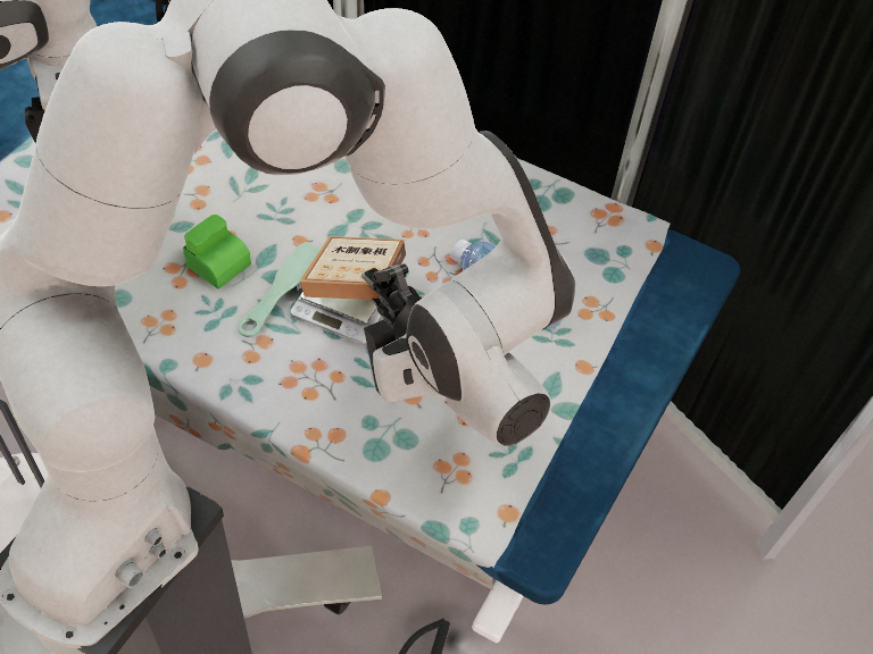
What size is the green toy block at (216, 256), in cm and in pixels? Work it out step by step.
True size: about 8.6 cm
Edges: (193, 227), (234, 277)
Apparent size = sqrt((234 - 193)^2 + (277 - 227)^2) = 65 px
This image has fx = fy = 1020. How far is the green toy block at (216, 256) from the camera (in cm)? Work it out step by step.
Distance = focal length * true size / apparent size = 1020 * 8.6 / 65 = 135.0 cm
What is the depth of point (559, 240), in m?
1.46
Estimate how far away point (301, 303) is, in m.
1.35
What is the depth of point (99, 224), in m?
0.74
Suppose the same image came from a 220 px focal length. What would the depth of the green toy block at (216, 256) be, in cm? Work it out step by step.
Distance = focal length * true size / apparent size = 220 * 8.6 / 65 = 29.1 cm
